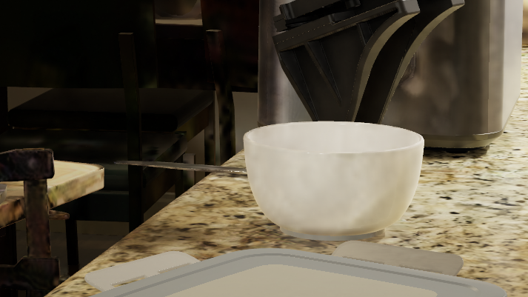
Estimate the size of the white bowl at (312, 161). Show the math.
Real size ~ 10.0 cm
Edge pixels: (249, 181), (418, 181)
Size in pixels = 418 - 249 = 169 px
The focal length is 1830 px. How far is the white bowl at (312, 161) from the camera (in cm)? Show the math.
Depth = focal length * real size / size in pixels = 1830 * 10.0 / 169 = 108.3 cm
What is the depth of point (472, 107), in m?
1.327
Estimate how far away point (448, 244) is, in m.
1.072
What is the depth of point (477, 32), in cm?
131.6
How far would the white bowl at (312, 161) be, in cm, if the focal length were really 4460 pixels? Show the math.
Depth = focal length * real size / size in pixels = 4460 * 10.0 / 169 = 263.9 cm
